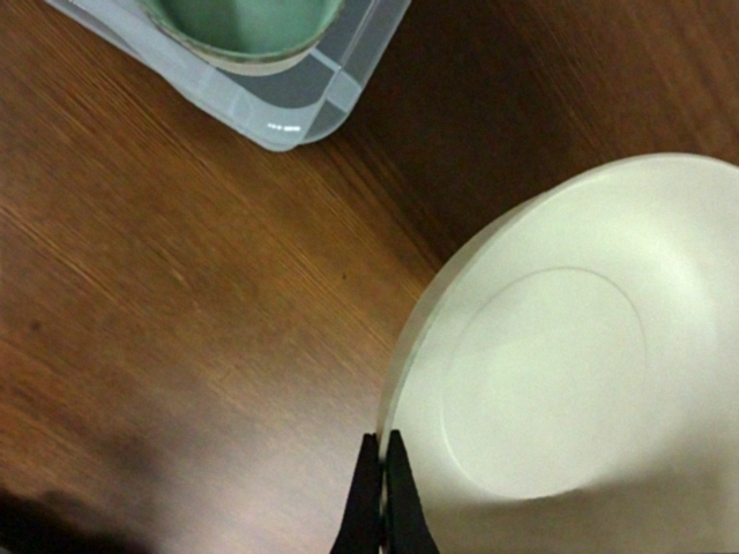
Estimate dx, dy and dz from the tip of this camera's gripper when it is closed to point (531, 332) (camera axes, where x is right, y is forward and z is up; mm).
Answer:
(71, 46, 29)

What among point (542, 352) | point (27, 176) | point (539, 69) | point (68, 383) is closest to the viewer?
point (542, 352)

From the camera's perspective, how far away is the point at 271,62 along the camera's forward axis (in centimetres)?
18.1

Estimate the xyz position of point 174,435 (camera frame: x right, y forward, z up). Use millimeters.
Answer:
(-140, 250, -115)

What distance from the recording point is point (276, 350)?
25.9 cm

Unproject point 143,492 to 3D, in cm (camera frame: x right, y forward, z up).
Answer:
(-16.3, 25.0, -15.5)

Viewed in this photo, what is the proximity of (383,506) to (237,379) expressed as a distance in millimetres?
183

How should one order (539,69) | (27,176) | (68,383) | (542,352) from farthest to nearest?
1. (539,69)
2. (68,383)
3. (27,176)
4. (542,352)

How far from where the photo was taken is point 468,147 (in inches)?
10.79

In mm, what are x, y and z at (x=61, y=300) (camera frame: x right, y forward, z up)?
(-197, 222, -15)

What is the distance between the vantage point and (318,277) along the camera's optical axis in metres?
0.26

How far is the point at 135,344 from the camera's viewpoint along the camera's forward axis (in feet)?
0.77

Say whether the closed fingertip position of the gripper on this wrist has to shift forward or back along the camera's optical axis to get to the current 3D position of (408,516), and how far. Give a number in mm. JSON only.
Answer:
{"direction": "back", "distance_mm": 34}

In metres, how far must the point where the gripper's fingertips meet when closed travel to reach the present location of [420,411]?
0.04

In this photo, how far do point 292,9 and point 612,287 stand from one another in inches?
9.47

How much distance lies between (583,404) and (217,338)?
0.23 m

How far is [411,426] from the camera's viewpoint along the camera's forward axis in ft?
0.49

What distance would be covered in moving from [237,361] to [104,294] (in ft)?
0.31

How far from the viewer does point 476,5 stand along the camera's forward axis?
260 millimetres

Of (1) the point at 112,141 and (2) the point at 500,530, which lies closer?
(2) the point at 500,530

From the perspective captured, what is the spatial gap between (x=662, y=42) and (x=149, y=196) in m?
0.44

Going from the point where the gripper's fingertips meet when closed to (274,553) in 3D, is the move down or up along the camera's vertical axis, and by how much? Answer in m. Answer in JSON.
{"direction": "down", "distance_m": 0.169}

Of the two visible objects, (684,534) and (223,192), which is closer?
(684,534)

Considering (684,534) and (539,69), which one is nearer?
(684,534)

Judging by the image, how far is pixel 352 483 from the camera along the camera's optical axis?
90mm

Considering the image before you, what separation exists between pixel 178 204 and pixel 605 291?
0.837ft

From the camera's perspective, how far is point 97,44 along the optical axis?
208mm
